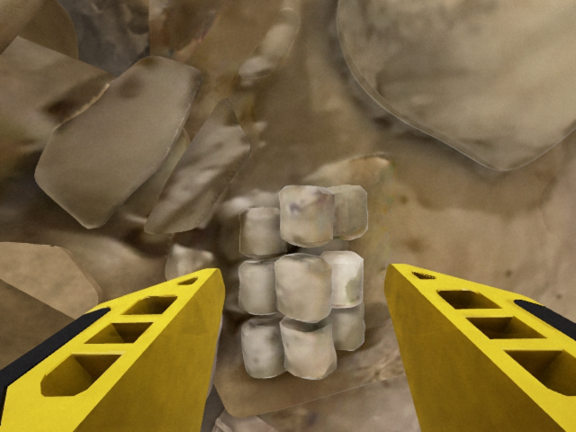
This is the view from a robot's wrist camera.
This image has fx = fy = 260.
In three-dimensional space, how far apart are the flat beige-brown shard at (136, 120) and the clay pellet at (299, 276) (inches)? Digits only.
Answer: 6.4
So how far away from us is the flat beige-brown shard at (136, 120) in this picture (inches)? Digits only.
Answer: 7.3
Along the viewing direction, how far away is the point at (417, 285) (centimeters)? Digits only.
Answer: 7.4
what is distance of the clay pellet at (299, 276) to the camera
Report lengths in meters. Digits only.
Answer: 0.186
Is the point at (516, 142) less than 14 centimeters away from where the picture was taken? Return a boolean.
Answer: false
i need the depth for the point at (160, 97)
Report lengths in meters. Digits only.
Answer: 0.193
